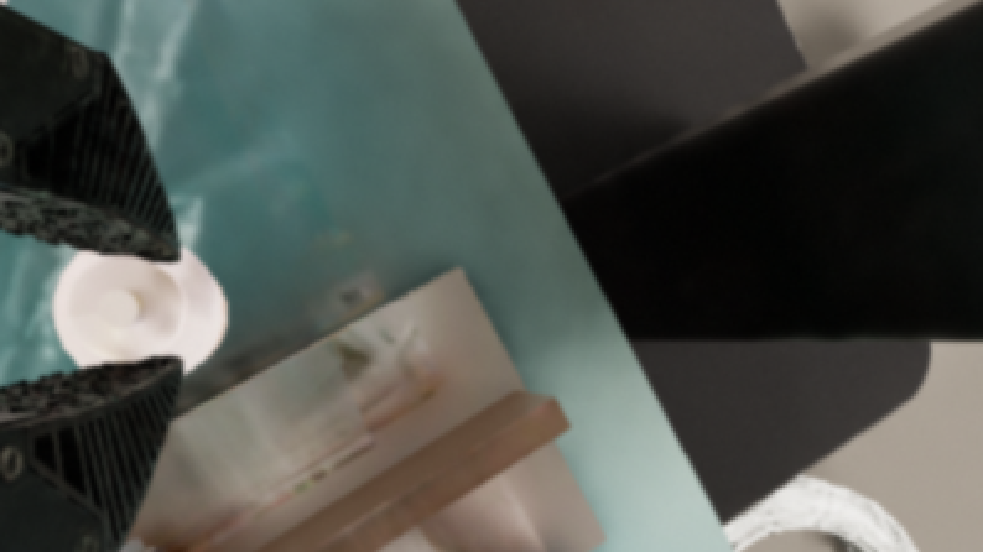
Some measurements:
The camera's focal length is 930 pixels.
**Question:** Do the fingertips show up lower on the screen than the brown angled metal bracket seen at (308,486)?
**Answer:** No.

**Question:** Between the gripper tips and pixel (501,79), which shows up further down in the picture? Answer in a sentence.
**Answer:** In the picture, the gripper tips appear further down.

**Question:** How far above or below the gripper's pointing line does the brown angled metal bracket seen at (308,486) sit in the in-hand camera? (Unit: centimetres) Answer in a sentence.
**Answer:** That's 7.3 cm down, gripper frame.

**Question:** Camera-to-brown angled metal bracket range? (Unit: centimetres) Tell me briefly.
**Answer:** 39.5 cm or so.

